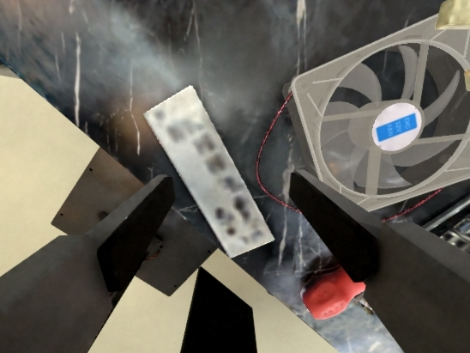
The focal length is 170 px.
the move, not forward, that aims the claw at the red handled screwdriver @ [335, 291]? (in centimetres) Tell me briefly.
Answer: 10.3cm right and 13.3cm down.
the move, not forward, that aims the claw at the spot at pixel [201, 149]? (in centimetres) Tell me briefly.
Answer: 2.4cm left and 0.2cm up.
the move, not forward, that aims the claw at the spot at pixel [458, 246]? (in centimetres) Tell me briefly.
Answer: 20.3cm right and 8.0cm down.
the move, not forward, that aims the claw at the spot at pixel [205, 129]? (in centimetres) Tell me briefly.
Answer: 2.0cm left and 2.0cm up.
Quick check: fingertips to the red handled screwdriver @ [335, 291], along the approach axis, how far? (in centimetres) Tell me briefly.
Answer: About 4.6cm along the axis.
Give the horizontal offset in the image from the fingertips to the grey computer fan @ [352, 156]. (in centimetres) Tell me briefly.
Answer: Something like 9.9cm right.
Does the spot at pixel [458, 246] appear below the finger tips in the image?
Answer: Yes.
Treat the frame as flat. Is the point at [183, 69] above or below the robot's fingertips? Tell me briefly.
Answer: In the frame, the point at [183, 69] is above the robot's fingertips.
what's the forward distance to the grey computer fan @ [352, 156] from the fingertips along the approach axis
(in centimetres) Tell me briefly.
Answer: 5.5cm in the pointing direction.
